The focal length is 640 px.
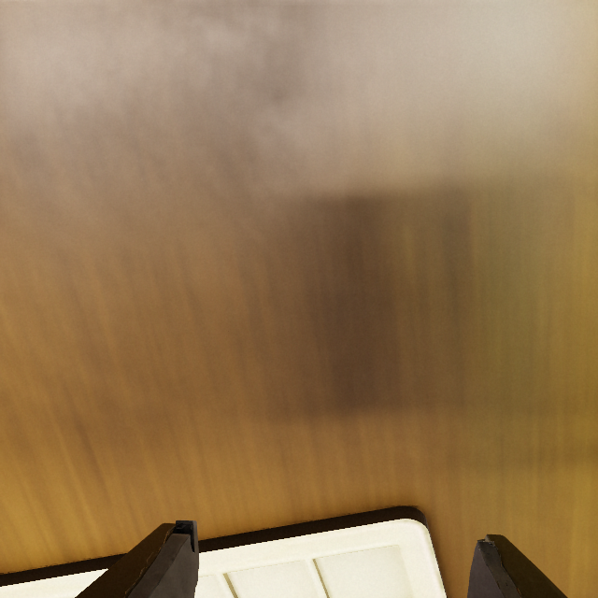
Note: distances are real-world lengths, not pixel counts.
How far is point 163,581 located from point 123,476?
0.12 m

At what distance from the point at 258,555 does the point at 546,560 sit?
0.292 ft

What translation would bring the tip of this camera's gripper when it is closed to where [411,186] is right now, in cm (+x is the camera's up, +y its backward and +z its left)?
(6.6, -5.3, -2.2)

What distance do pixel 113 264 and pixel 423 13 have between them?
0.09 meters

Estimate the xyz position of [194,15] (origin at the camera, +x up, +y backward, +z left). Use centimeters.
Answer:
(6.0, -13.5, 2.2)

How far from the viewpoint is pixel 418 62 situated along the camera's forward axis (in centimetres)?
13.7

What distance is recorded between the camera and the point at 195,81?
0.462 feet

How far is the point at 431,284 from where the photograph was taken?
6.26 inches

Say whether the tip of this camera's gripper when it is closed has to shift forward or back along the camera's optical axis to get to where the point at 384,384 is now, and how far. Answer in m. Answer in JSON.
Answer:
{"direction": "forward", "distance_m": 0.077}

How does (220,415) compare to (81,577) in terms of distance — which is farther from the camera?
(81,577)

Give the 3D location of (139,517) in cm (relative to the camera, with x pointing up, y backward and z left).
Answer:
(-6.8, -19.8, 5.0)

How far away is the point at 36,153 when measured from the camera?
5.89 inches

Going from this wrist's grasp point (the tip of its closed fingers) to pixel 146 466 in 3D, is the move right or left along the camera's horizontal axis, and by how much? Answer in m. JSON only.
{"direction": "left", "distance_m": 0.050}

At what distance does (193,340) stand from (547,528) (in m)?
0.12

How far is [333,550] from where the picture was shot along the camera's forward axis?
0.19 m

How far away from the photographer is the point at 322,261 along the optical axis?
158 millimetres

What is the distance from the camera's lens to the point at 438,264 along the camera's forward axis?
0.514 ft

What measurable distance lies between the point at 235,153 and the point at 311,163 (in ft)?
0.06

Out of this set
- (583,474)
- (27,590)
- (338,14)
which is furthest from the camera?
(27,590)

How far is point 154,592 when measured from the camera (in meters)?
0.07

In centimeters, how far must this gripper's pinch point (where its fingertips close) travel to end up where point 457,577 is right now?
12.6

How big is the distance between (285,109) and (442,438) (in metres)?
0.10

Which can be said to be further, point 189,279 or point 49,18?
point 189,279

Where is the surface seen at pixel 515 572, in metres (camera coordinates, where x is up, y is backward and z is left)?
(-0.034, -0.080, -0.027)

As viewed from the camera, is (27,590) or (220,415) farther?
(27,590)

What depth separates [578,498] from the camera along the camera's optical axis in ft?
0.61

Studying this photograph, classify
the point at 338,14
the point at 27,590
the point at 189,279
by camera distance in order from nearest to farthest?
the point at 338,14 → the point at 189,279 → the point at 27,590
